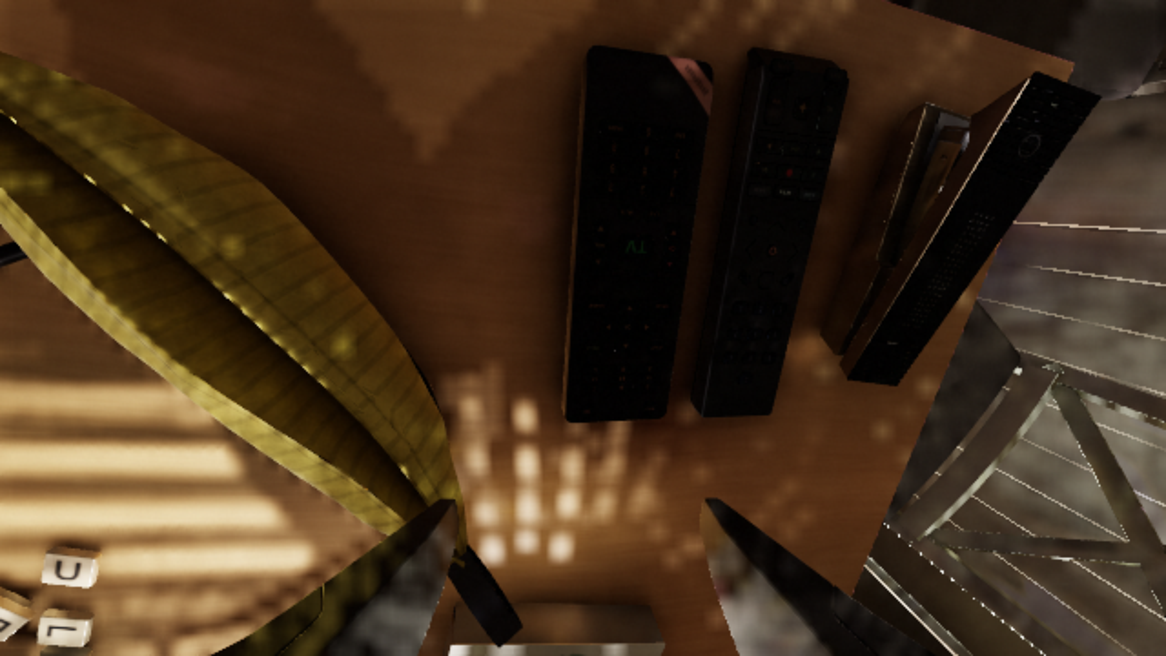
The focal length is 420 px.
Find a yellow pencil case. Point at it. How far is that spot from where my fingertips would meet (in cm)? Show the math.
Where the fingertips would meet: pixel (579, 508), depth ~ 11.0 cm
Yellow pencil case: pixel (97, 219), depth ~ 12.2 cm
Forward = object depth - fingertip depth = 12.2 - 11.0 = 1.2 cm
Right of the fingertips ~ -14.1 cm
Down from the fingertips ~ -7.9 cm
Straight-line distance = sqrt(forward**2 + right**2 + down**2) = sqrt(1.2**2 + (-14.1)**2 + (-7.9)**2) = 16.2 cm
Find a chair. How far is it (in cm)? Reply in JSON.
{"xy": [975, 389], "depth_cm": 63.9}
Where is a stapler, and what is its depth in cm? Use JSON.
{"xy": [924, 261], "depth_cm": 19.4}
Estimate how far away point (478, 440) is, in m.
0.223
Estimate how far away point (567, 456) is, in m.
0.238
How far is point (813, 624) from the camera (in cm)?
6.4
